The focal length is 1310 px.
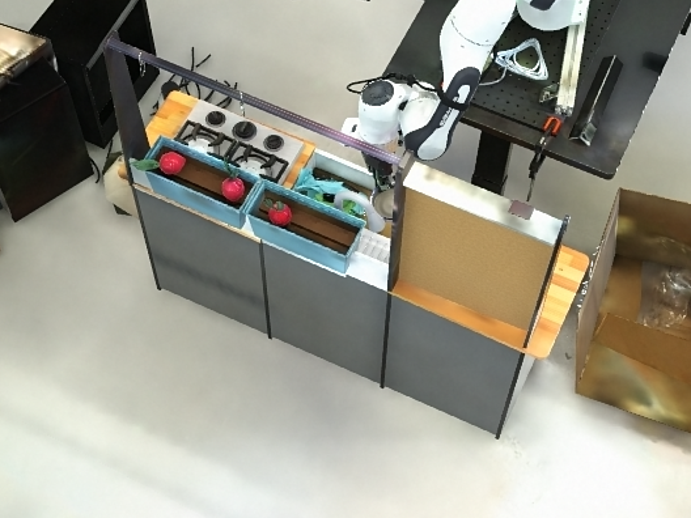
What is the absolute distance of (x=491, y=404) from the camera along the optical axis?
10.820 ft

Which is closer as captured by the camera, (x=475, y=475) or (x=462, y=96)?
(x=462, y=96)

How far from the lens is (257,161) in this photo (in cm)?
316.8

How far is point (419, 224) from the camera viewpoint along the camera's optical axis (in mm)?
2782

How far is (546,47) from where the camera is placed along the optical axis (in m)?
3.18

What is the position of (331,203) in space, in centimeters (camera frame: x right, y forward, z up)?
(-3.3, 315.4, 13.4)

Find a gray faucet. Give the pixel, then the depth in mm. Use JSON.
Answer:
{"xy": [376, 223], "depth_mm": 2934}

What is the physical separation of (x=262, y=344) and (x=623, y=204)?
104.2cm

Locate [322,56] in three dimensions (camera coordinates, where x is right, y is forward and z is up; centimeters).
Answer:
(-7.1, 405.6, 62.4)

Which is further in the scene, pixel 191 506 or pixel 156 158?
pixel 191 506

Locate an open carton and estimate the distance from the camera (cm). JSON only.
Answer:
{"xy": [639, 370], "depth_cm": 336.3}

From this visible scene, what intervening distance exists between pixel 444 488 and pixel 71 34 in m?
1.58

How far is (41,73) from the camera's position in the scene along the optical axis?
3457mm

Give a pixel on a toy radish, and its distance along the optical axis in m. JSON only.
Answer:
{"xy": [169, 162], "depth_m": 2.991}

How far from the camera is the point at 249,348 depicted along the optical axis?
3.58 meters

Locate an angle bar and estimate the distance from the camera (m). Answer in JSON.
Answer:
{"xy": [602, 84], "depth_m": 3.118}

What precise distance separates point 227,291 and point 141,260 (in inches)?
14.57

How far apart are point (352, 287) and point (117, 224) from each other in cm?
95.6

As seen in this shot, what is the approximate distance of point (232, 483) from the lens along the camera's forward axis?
3396 millimetres

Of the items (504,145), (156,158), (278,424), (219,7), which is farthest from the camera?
(219,7)

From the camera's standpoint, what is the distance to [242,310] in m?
3.52
